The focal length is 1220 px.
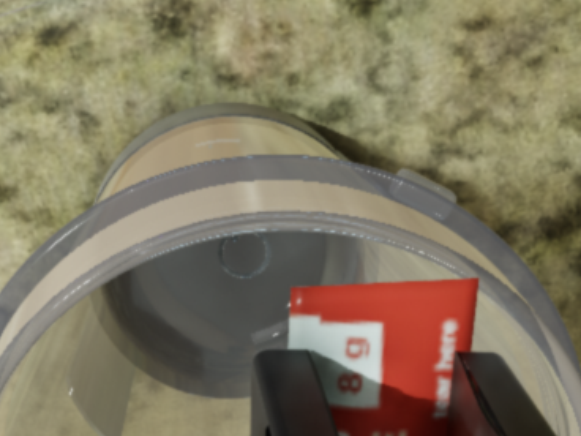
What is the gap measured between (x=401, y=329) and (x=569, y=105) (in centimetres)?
17.8

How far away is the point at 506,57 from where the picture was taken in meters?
0.325

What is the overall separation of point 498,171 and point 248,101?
0.069 meters

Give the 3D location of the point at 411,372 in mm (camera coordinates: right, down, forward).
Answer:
(17, 21, 169)

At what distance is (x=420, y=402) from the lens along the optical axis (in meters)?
0.170

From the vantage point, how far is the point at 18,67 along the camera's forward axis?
313 mm

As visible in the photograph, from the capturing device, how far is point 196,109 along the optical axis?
0.310 meters

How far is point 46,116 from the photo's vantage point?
317mm

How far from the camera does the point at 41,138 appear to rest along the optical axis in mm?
318

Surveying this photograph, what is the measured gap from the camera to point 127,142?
0.321 m

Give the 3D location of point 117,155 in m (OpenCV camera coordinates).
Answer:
(-0.046, -0.017, 0.322)

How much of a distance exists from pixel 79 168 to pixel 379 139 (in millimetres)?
80

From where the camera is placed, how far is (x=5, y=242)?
32.5 centimetres

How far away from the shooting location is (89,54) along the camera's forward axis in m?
0.314

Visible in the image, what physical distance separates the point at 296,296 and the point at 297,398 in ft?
0.061

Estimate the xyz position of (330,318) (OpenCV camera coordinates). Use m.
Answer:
(0.005, 0.014, 0.166)
